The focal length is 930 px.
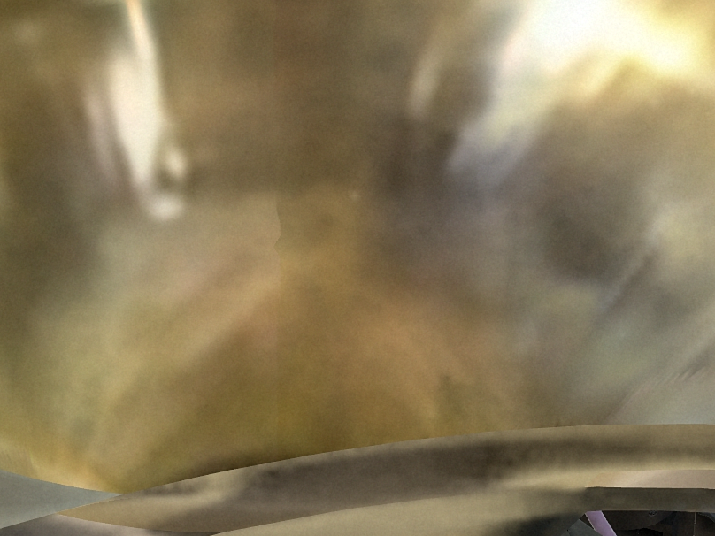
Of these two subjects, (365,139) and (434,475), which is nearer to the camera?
(434,475)

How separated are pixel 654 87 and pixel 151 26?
46 millimetres

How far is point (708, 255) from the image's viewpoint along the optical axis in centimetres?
6.6

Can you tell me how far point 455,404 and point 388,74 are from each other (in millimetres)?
34

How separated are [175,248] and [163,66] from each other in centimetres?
1.8

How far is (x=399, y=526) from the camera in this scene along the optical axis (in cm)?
3.0

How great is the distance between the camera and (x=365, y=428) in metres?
0.105

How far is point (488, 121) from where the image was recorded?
0.088 metres

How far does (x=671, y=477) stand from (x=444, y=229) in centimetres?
5.6

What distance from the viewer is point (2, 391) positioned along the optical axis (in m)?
0.073

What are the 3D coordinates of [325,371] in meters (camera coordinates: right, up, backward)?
(-0.004, -0.011, -0.102)

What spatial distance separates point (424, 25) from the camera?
0.090 m

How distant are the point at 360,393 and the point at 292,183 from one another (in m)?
0.025

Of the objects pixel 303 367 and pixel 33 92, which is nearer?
pixel 33 92

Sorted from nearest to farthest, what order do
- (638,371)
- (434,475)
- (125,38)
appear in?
(434,475) → (638,371) → (125,38)

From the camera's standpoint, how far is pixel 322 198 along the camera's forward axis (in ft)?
0.308

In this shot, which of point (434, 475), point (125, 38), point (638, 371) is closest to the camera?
point (434, 475)

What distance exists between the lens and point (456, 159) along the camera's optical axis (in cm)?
8.9

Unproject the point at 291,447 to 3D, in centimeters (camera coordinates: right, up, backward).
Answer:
(-0.8, -2.1, -10.8)

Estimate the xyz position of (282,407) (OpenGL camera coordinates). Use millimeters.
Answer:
(-8, -16, -105)

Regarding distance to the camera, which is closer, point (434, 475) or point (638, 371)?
point (434, 475)

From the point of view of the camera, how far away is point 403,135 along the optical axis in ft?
0.299
